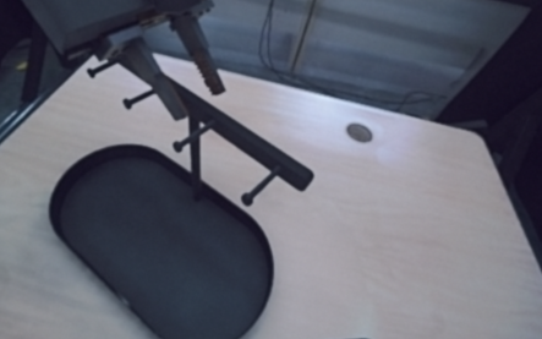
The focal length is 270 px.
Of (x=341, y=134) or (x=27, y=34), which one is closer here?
(x=341, y=134)

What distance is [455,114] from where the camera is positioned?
1380 mm

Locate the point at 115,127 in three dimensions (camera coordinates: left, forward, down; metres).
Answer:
(0.258, 0.417, -0.070)

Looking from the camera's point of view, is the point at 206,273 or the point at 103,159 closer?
the point at 206,273

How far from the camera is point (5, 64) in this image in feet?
4.016

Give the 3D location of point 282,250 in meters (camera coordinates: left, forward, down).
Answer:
(-0.011, 0.371, 0.103)

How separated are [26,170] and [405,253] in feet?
1.777

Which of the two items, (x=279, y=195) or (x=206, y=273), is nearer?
(x=206, y=273)

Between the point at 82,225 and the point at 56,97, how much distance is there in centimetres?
26.0

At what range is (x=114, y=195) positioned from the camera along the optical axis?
1.164 ft

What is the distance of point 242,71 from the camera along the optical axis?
5.142 feet

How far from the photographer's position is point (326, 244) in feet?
1.279

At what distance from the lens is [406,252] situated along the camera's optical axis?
410 millimetres

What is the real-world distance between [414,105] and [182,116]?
1.774 meters

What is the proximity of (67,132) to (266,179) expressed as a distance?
0.382 m

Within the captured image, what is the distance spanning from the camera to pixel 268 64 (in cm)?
160.2

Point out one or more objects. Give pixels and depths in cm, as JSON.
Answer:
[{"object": "black oval tray", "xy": [182, 272], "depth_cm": 32.5}]

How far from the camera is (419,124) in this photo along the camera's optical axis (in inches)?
22.72
